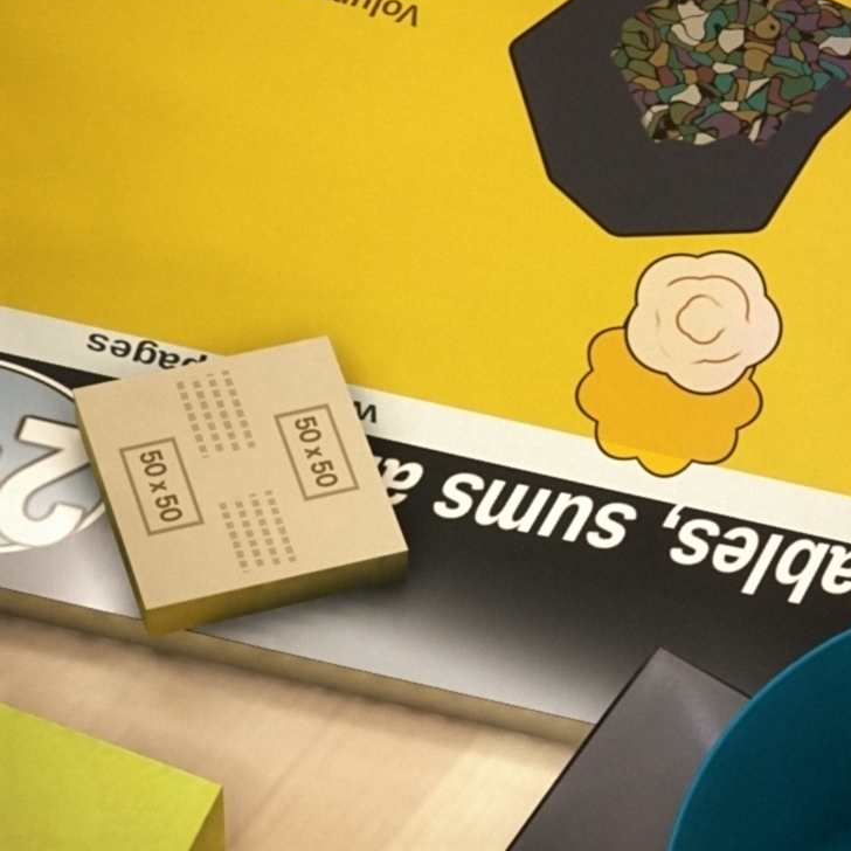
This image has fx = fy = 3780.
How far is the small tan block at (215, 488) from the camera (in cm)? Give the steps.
Physical size ≈ 5.1 cm
Edges: (107, 515), (371, 451)
Apparent size = √((371 - 107)² + (515 - 451)²) = 272 px
Depth = focal length · physical size / apparent size = 3780 · 5.1 / 272 = 70.9 cm
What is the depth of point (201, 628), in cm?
70.0
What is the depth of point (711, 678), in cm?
64.7
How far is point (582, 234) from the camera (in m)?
0.760
